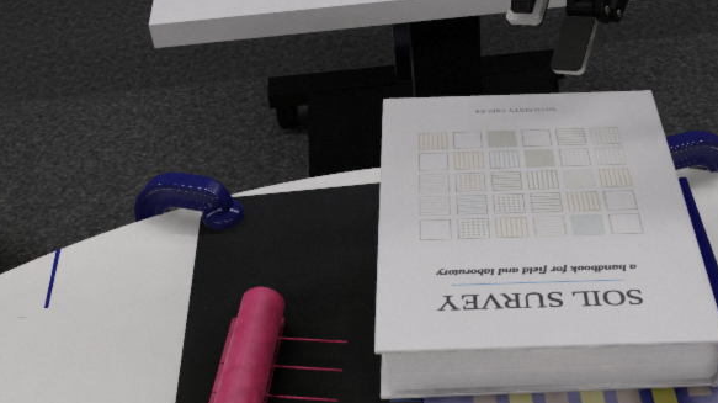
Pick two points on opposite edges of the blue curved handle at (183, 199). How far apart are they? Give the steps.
Physical size ≈ 8.1 cm
Endpoints: (138, 195), (242, 205)
Apparent size = √((242 − 138)² + (205 − 195)²) = 104 px
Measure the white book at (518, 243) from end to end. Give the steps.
Physical size ≈ 18.0 cm
Endpoints: (378, 249), (695, 237)
Apparent size = √((695 − 378)² + (249 − 237)²) = 317 px
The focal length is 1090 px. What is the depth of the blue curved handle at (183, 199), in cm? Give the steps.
Distance = focal length × physical size / apparent size = 1090 × 8.1 / 104 = 84.9 cm
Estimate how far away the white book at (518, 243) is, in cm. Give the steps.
Distance = focal length × physical size / apparent size = 1090 × 18.0 / 317 = 61.9 cm
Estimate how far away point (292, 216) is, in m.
0.833
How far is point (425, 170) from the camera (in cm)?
67.1
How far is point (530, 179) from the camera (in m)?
0.663
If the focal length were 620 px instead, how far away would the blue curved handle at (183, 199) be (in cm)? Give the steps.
Distance = focal length × physical size / apparent size = 620 × 8.1 / 104 = 48.3 cm
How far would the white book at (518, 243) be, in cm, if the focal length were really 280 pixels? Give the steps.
Distance = focal length × physical size / apparent size = 280 × 18.0 / 317 = 15.9 cm
